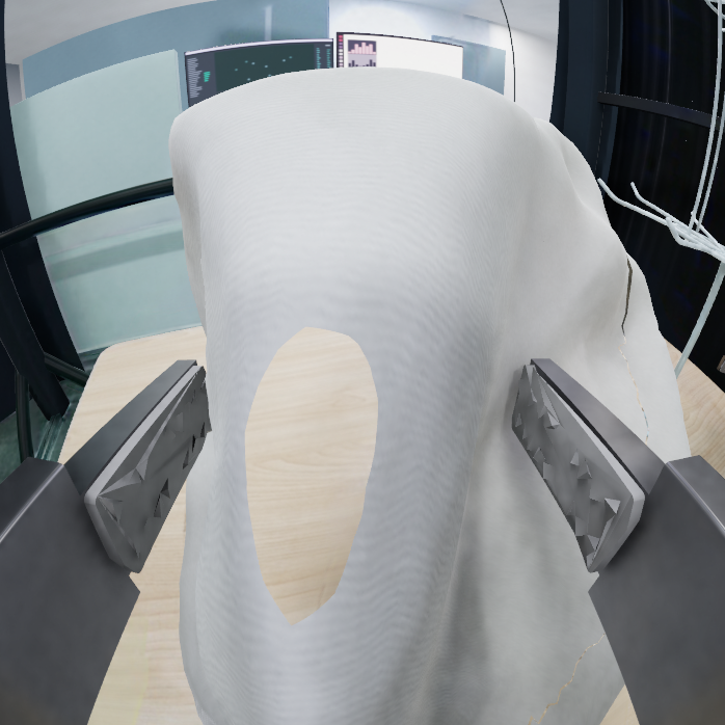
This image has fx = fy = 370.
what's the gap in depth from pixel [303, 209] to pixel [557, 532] 58mm
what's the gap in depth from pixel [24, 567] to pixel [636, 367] 89mm
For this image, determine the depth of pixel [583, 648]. 67mm
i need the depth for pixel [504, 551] 70mm
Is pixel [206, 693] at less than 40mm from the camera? Nope
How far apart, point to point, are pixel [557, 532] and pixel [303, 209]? 95mm
